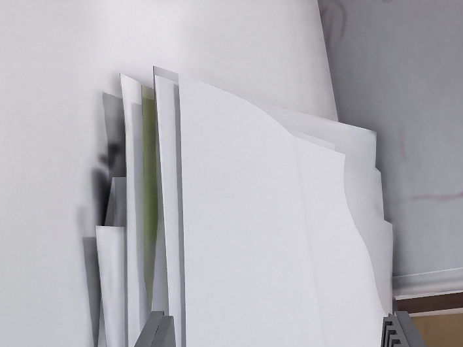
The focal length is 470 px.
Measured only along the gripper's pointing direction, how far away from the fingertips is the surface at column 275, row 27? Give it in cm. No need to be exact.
28 cm

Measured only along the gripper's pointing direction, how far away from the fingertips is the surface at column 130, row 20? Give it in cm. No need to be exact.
16 cm

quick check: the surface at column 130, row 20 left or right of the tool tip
left

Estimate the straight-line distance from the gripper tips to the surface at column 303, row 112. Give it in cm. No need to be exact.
26 cm

